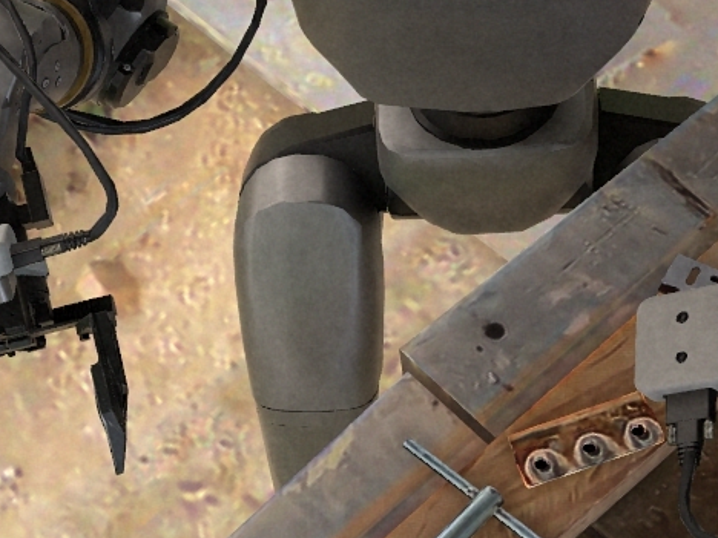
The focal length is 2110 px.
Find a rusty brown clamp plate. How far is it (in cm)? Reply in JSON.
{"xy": [585, 437], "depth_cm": 108.1}
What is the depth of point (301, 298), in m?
1.355
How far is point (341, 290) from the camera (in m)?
1.349
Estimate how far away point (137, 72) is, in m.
1.165
